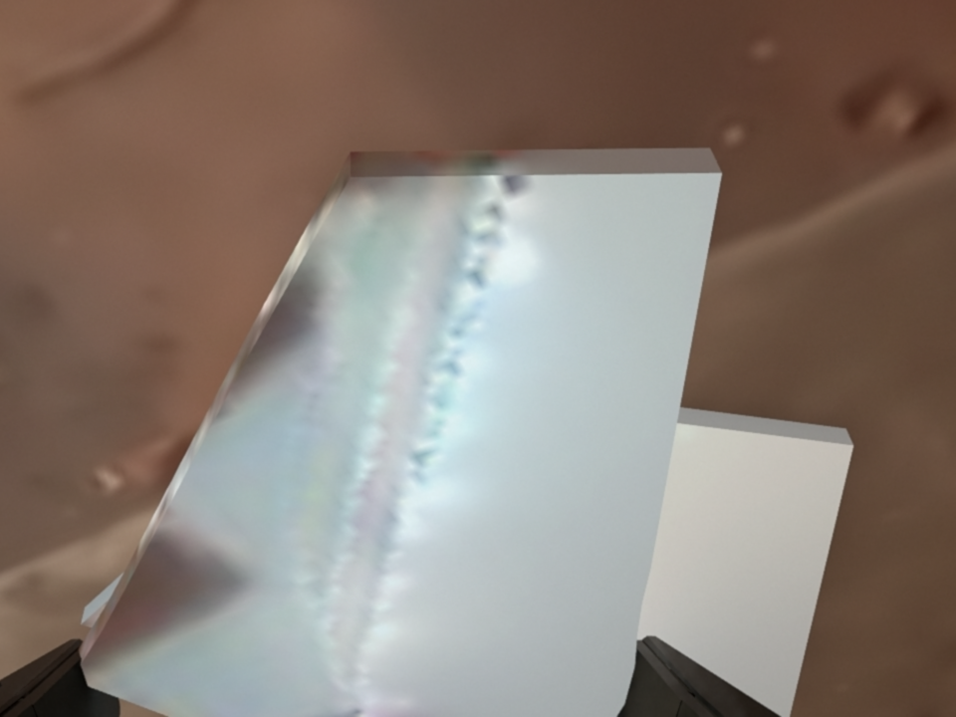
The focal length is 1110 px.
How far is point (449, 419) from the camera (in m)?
0.077
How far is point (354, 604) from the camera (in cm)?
9.1
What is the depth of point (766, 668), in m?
0.159
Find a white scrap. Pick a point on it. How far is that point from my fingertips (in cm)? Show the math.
Where the fingertips would meet: at (359, 624), depth ≈ 10.0 cm
White scrap: at (505, 355), depth ≈ 7.3 cm
Ahead = object depth - fingertip depth = 7.3 - 10.0 = -2.7 cm
Right of the fingertips ≈ 1.1 cm
Down from the fingertips ≈ -2.4 cm
Distance = sqrt(ahead^2 + right^2 + down^2) = sqrt((-2.7)^2 + 1.1^2 + (-2.4)^2) = 3.8 cm
